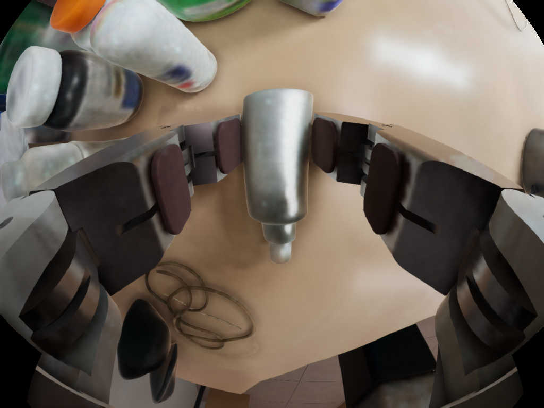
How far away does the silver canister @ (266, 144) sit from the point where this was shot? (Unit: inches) around 4.8 inches
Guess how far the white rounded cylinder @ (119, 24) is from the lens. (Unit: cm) around 4.9 centimeters
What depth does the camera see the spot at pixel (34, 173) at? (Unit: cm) around 5.5 centimeters
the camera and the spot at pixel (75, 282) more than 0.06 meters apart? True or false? false
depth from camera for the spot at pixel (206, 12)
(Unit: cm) around 11.4 centimeters
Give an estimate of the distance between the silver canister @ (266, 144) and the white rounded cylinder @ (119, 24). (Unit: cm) around 9.9 centimeters
